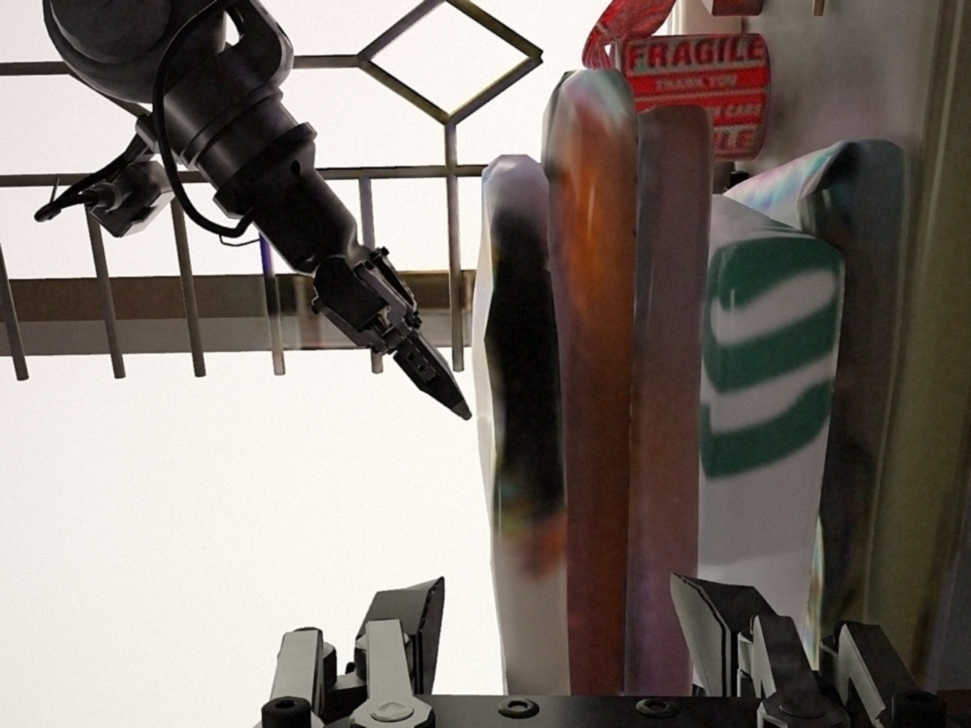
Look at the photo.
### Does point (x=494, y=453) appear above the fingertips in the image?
yes

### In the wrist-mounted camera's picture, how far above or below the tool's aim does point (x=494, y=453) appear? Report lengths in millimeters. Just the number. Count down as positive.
-19

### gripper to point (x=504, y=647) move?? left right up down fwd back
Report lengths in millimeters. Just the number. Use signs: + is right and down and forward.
-13, 45, 76

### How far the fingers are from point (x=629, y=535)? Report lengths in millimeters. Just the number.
143

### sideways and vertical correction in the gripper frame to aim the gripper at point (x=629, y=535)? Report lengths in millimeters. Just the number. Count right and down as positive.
34, 23

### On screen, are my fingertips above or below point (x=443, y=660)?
above

